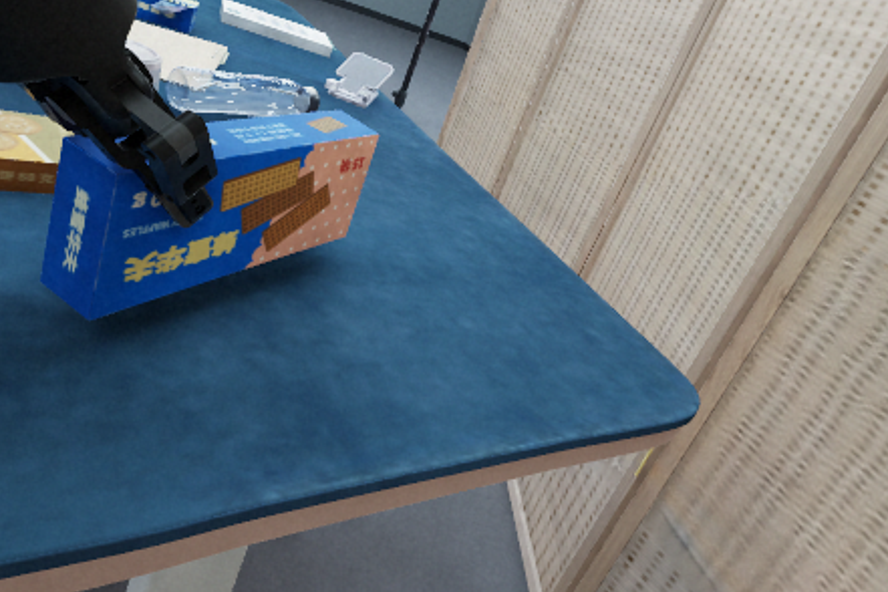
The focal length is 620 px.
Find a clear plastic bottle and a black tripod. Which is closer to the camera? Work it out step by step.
Clear plastic bottle: pixel (292, 97), depth ≈ 77.2 cm
Black tripod: pixel (401, 93), depth ≈ 189.7 cm
Depths: 77.2 < 189.7
Closer to the camera: clear plastic bottle
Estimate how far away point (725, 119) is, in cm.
106.0
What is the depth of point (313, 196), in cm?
45.7
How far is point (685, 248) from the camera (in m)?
1.058
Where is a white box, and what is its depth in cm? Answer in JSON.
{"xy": [276, 33], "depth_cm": 113.1}
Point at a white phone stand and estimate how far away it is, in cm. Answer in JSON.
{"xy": [355, 83], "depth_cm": 98.8}
